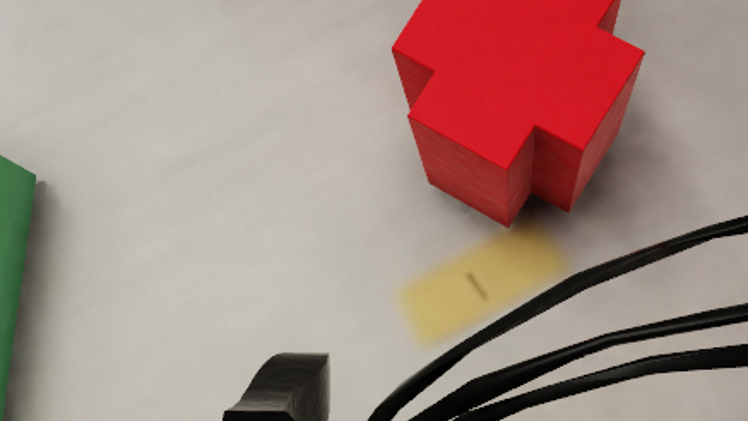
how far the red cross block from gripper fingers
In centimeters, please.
about 4.7 cm
